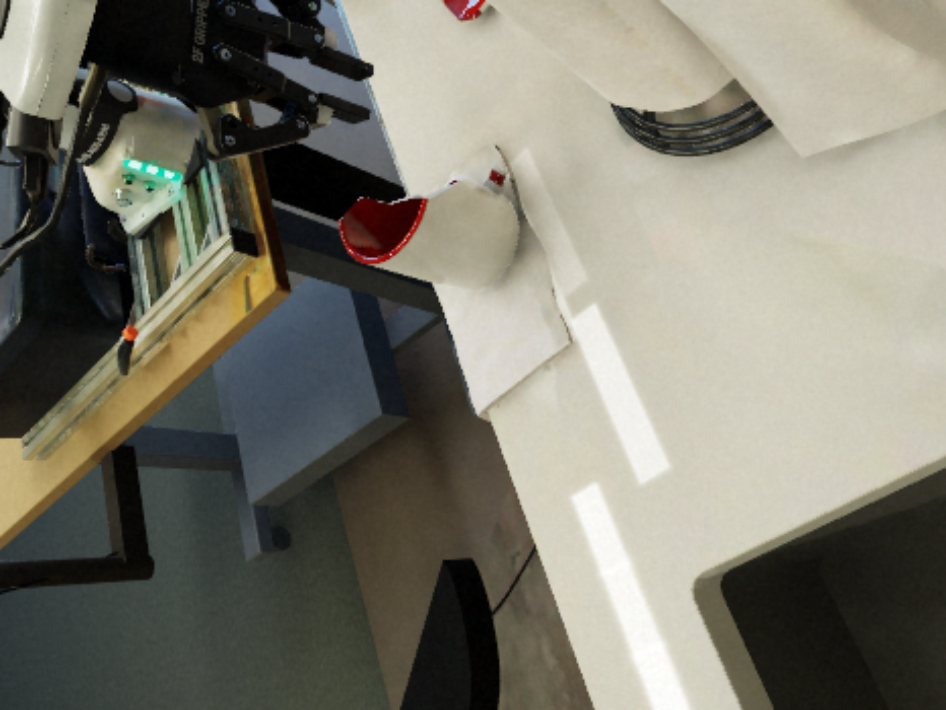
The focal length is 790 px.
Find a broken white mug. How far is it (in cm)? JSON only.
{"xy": [425, 234], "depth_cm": 52.7}
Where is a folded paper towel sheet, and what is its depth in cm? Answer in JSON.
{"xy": [516, 333], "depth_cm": 59.3}
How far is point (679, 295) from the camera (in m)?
0.516
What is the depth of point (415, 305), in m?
1.704
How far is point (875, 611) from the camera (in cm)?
62.8
